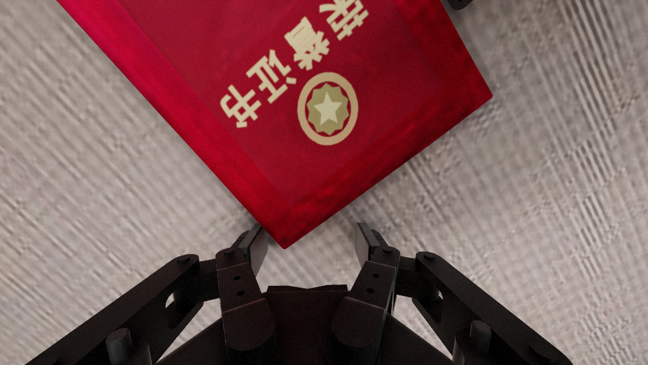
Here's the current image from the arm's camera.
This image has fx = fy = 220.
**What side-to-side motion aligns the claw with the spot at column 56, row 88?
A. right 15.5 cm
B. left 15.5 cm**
B

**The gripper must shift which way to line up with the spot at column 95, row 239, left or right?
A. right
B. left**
B

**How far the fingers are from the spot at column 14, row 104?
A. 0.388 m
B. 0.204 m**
B

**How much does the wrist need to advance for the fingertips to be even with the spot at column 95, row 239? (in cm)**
1.0 cm

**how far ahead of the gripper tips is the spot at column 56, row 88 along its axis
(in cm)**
0.6 cm

